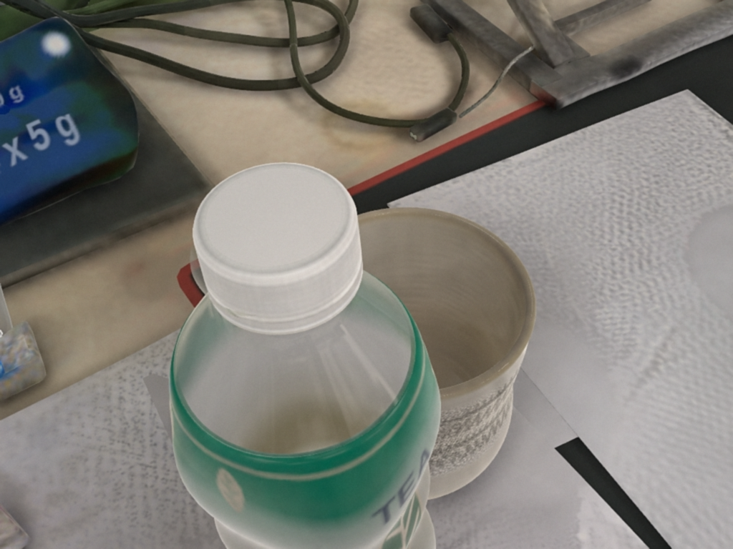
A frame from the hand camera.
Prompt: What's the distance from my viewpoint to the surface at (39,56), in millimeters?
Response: 460mm

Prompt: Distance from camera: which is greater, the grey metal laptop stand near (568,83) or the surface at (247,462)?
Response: the grey metal laptop stand near (568,83)

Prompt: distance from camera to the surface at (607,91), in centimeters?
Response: 53.3cm

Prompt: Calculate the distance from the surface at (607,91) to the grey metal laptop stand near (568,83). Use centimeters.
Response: 3.0cm

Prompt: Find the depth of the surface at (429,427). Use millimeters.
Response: 195mm

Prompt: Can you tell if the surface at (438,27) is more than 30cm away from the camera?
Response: yes

